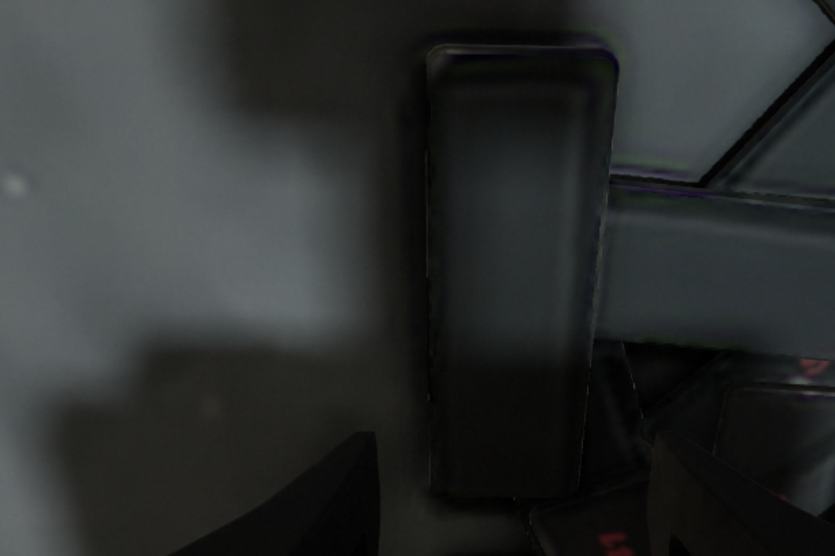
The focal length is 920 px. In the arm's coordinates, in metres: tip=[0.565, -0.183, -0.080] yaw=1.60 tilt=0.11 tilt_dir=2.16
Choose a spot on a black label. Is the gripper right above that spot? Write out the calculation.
Black label: at (512, 420)
Spot straight below the gripper: (505, 427)
Offset right in the picture ≈ 0.001 m
Offset up in the picture ≈ 0.001 m
Picture right, in the arm's axes = (cos(yaw), sin(yaw)) = (cos(1.60), sin(1.60)) = (-0.029, 1.000)
Picture up, in the arm's axes = (-sin(yaw), cos(yaw)) = (-1.000, -0.029)
Move = offset right × picture right + offset up × picture up = 0.001 × (-0.029, 1.000) + 0.001 × (-1.000, -0.029) = (-0.001, 0.001) m
Target = tip + move = (0.565, -0.183) + (-0.001, 0.001) = (0.564, -0.182) m
Length of the move = √((-0.001)² + 0.001²) = 0.001 m
Lined up (within 0.02 m)? 0.001 < 0.02, so yes
